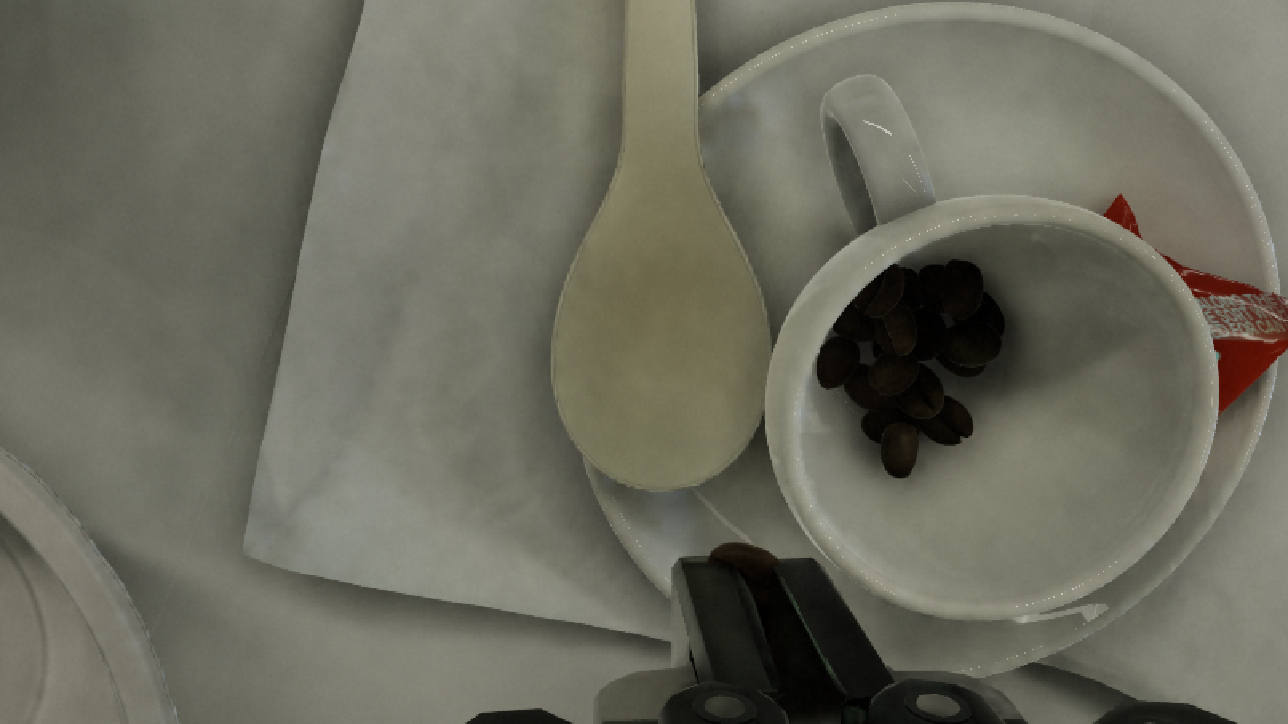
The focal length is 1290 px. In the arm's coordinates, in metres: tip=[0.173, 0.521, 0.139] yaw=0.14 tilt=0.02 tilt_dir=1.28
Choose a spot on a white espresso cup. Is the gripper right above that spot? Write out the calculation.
White espresso cup: pixel (1082, 464)
Going straight down, the gripper lands at: (673, 462)
Gap right in the picture ≈ 0.062 m
Gap up in the picture ≈ 0.006 m
Picture right, in the arm's axes = (cos(yaw), sin(yaw)) = (cos(0.14), sin(0.14)) = (0.990, 0.140)
Picture up, in the arm's axes = (-sin(yaw), cos(yaw)) = (-0.140, 0.990)
Move = gap right × picture right + gap up × picture up = 0.062 × (0.990, 0.140) + 0.006 × (-0.140, 0.990) = (0.061, 0.015) m
Goal = tip + move = (0.173, 0.521) + (0.061, 0.015) = (0.234, 0.536) m
Length of the move = √(0.061² + 0.015²) = 0.063 m
Lined up (within 0.02 m)? 0.063 ≥ 0.02, so no
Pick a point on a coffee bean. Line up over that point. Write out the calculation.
Coffee bean: pixel (959, 290)
Going straight down, the gripper lands at: (673, 462)
Gap right in the picture ≈ 0.046 m
Gap up in the picture ≈ 0.033 m
Picture right, in the arm's axes = (cos(yaw), sin(yaw)) = (cos(0.14), sin(0.14)) = (0.990, 0.140)
Picture up, in the arm's axes = (-sin(yaw), cos(yaw)) = (-0.140, 0.990)
Move = gap right × picture right + gap up × picture up = 0.046 × (0.990, 0.140) + 0.033 × (-0.140, 0.990) = (0.041, 0.039) m
Goal = tip + move = (0.173, 0.521) + (0.041, 0.039) = (0.214, 0.560) m
Length of the move = √(0.041² + 0.039²) = 0.057 m
Lined up to begin with (within 0.02 m)? 0.057 ≥ 0.02, so no
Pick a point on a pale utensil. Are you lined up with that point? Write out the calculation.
Pale utensil: pixel (689, 344)
Going straight down, the gripper lands at: (673, 462)
Gap right in the picture ≈ 0.001 m
Gap up in the picture ≈ 0.025 m
Picture right, in the arm's axes = (cos(yaw), sin(yaw)) = (cos(0.14), sin(0.14)) = (0.990, 0.140)
Picture up, in the arm's axes = (-sin(yaw), cos(yaw)) = (-0.140, 0.990)
Move = gap right × picture right + gap up × picture up = 0.001 × (0.990, 0.140) + 0.025 × (-0.140, 0.990) = (-0.003, 0.025) m
Goal = tip + move = (0.173, 0.521) + (-0.003, 0.025) = (0.170, 0.546) m
Length of the move = √((-0.003)² + 0.025²) = 0.025 m
Lined up (within 0.02 m)? 0.025 ≥ 0.02, so no
